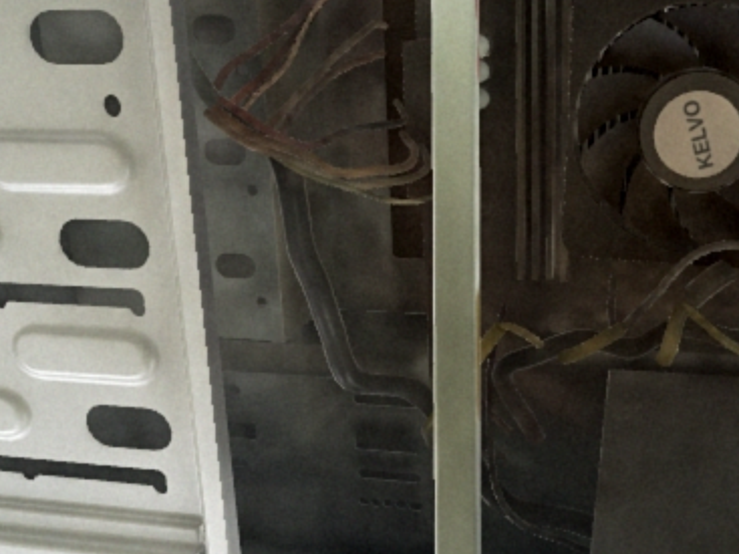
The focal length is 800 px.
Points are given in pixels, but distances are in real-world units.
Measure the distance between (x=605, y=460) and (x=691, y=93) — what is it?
0.348 feet

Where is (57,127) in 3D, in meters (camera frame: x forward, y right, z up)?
(0.151, -0.054, 0.027)

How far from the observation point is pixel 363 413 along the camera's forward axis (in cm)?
32.0

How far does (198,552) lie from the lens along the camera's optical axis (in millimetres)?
168

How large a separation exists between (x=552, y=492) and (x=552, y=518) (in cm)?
6.2

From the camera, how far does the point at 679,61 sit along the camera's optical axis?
201mm

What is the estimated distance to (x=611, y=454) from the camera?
0.756 feet

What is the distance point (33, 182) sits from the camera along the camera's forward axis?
15.5 cm

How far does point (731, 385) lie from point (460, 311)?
0.623 feet

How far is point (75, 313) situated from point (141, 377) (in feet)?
0.06

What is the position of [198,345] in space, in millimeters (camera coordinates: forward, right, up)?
(150, -29, -12)

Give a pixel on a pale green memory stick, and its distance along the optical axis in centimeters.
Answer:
[460, 474], 11.6 centimeters

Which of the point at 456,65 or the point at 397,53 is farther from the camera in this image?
the point at 397,53

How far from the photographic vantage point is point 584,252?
0.22 meters

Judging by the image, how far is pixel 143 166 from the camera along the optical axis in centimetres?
14.8

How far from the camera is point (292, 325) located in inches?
10.86
